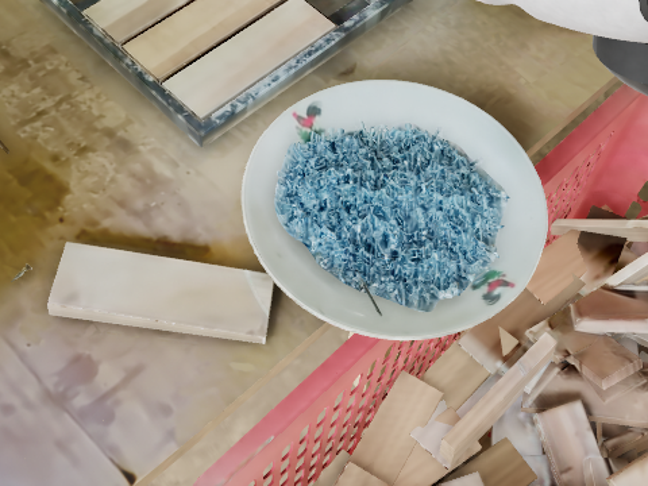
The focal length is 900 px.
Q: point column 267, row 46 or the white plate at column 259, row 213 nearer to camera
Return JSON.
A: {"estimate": "white plate at column 259, row 213"}
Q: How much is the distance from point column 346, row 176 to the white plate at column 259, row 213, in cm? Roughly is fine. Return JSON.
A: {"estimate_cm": 7}
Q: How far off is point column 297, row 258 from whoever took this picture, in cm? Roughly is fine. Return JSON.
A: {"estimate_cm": 63}
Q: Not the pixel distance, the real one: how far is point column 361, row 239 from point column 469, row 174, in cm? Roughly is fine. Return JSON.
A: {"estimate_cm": 10}
